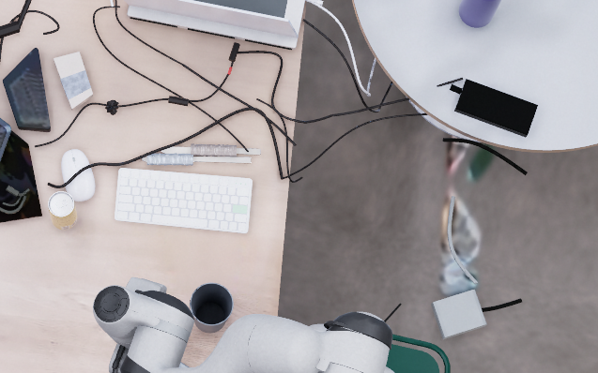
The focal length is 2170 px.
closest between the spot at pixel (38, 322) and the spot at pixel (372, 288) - the spot at pixel (38, 322)
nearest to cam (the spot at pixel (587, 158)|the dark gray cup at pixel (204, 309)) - the dark gray cup at pixel (204, 309)
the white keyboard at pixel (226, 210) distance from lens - 4.47 m
